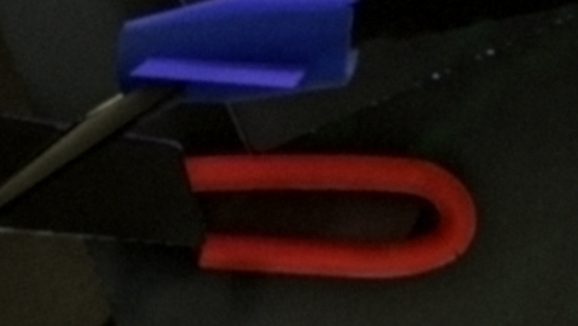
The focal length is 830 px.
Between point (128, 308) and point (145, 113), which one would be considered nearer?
point (145, 113)

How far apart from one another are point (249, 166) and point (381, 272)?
0.038 meters

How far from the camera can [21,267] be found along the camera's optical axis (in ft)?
3.091

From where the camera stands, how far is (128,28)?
7.0 centimetres

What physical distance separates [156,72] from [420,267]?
0.139 m

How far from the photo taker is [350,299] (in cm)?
20.1

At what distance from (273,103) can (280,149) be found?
0.054ft

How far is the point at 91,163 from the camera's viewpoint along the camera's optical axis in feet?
0.573

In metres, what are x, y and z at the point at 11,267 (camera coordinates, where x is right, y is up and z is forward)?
(-0.320, -0.121, 0.940)

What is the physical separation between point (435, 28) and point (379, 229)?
0.132m

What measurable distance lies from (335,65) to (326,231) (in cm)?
12.9

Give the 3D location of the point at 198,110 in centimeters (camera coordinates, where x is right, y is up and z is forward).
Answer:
(-2.1, 1.2, 19.4)

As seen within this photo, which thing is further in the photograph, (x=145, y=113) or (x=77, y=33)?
(x=77, y=33)

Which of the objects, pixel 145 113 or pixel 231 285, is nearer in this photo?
pixel 145 113

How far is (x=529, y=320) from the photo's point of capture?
20.7 centimetres

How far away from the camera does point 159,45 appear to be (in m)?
0.067

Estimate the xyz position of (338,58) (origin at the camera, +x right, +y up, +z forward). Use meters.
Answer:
(0.004, 0.008, 0.064)

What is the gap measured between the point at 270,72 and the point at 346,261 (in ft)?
0.432

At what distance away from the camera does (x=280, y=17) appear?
0.064 m

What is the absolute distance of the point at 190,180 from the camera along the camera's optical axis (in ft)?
0.590

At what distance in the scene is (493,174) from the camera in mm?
204
